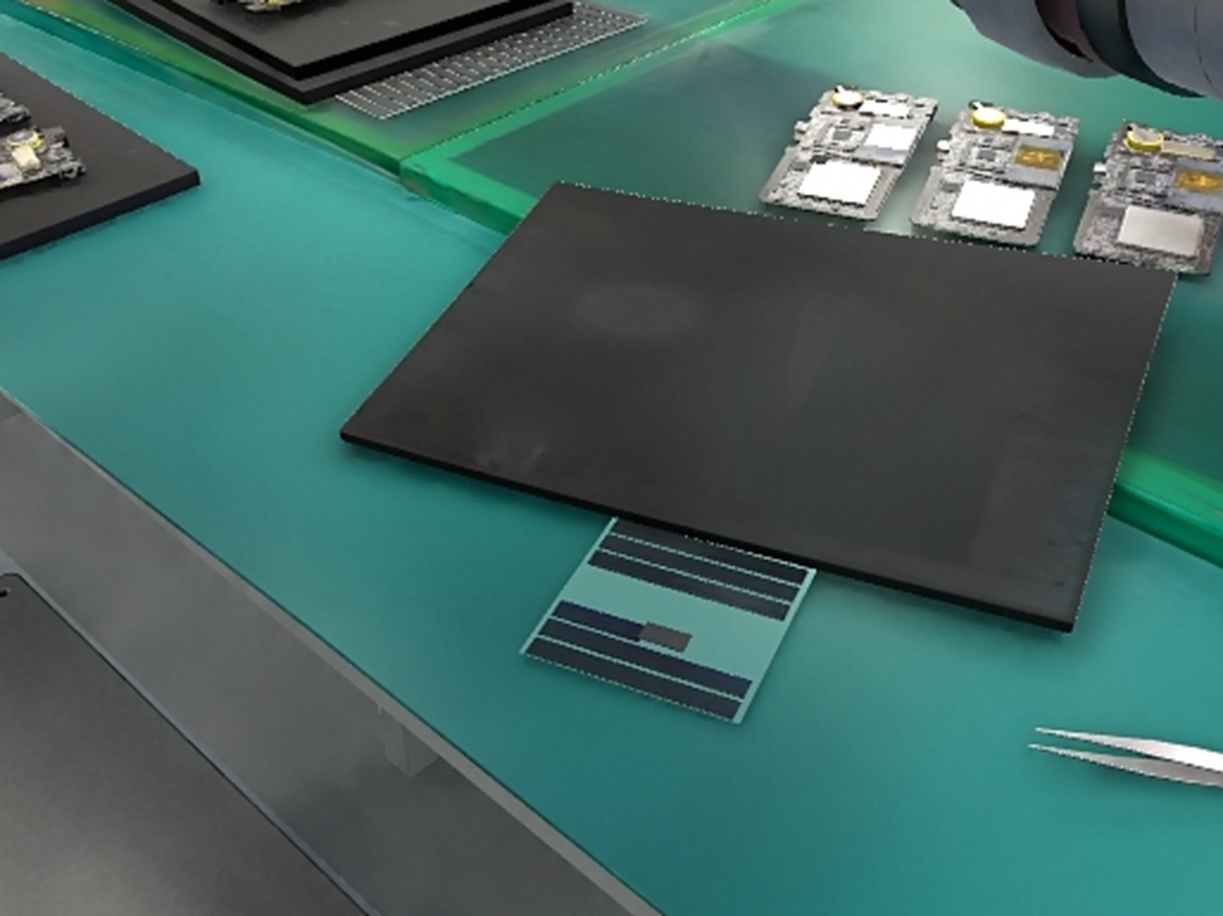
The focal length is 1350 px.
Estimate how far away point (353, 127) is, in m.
0.91
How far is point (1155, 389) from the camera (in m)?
0.64
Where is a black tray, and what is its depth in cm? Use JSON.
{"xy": [881, 438], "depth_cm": 61.8}
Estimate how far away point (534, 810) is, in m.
0.49
